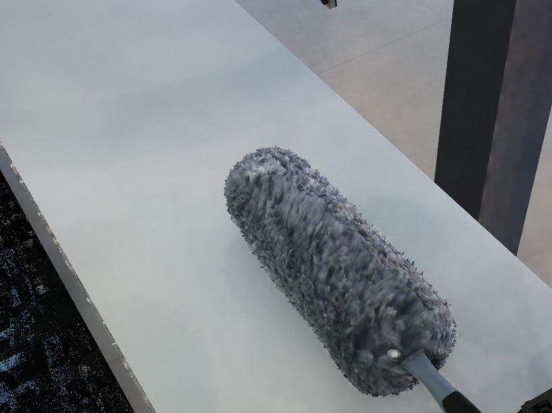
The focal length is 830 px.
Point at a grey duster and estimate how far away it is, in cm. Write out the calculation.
Pixel: (384, 327)
Edges: (334, 361), (432, 285)
Span in pixels = sqrt((432 - 334)^2 + (361 - 285)^2) = 124 px
True span: about 10.8 cm
Depth = focal length * true span / span in pixels = 830 * 10.8 / 124 = 72.3 cm
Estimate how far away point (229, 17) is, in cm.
119.8
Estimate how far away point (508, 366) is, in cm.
77.2
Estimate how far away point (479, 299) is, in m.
0.827
